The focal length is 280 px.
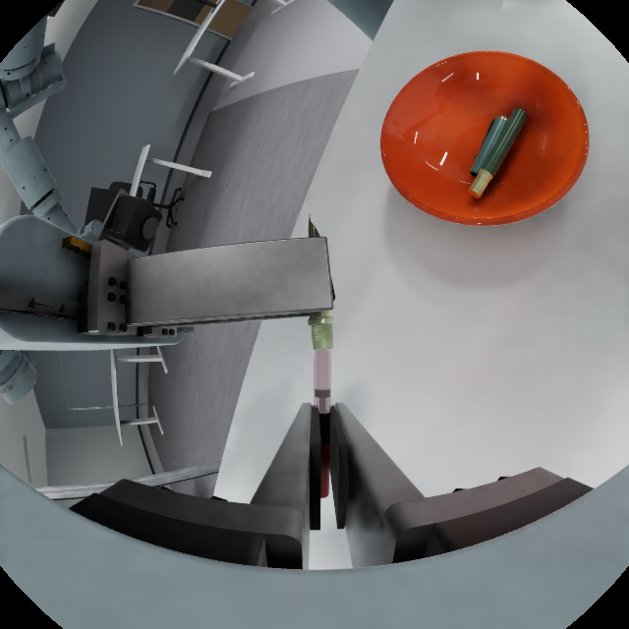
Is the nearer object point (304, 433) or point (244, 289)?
point (304, 433)

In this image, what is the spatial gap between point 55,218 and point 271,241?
525 mm

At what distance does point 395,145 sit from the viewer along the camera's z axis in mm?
185

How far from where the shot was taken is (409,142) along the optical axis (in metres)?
0.186

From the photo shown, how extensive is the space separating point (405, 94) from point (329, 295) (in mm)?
195

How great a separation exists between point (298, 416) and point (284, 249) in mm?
63

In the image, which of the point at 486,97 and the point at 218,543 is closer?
the point at 218,543

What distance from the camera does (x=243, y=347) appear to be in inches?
77.09

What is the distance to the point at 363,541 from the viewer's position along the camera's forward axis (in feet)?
0.124

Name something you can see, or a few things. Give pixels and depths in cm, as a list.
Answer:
- teal pen cap (478,163): 15.2 cm
- green pen barrel (513,132): 12.8 cm

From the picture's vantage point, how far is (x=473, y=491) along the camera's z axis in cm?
2.7

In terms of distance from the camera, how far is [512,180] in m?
0.146

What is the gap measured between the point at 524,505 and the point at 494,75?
0.256 m

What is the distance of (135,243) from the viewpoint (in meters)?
0.119

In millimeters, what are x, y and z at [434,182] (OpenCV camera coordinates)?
(92, -101, 181)

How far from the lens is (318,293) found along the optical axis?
4.17 inches

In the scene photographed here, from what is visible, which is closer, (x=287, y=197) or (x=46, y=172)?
(x=46, y=172)

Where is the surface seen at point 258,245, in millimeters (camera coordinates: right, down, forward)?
(-22, -28, 107)
